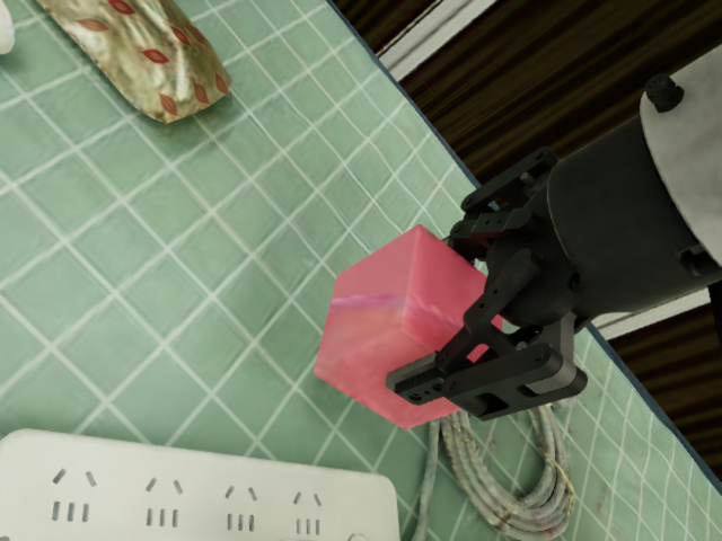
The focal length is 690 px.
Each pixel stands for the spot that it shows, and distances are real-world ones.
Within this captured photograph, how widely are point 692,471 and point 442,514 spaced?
16.76 inches

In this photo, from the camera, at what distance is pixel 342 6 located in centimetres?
108.7

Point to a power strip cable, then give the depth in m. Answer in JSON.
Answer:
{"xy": [429, 468], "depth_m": 0.489}

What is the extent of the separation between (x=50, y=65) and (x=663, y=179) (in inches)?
13.98

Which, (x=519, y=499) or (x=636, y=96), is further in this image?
(x=636, y=96)

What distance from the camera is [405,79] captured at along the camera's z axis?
1.043m

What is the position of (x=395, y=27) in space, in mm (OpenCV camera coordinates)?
(51, -359, 1025)

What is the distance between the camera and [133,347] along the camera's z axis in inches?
15.02

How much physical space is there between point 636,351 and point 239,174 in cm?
77.5

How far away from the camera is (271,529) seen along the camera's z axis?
35.9 centimetres

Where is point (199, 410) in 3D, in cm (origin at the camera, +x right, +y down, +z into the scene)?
(-9.2, 7.9, 39.3)

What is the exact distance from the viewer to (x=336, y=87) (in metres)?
0.615

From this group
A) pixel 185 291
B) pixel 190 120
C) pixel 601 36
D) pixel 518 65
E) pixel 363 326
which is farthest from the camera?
pixel 518 65

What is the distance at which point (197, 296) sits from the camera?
1.389 ft

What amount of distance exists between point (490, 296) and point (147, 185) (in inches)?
9.22

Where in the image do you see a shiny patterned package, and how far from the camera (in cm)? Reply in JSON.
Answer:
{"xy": [172, 85], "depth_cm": 44.2}

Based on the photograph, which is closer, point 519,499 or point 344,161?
point 519,499

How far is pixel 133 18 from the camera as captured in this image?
1.442 ft

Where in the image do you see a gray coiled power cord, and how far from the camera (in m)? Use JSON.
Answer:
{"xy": [464, 466], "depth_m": 0.504}

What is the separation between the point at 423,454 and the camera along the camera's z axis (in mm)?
499
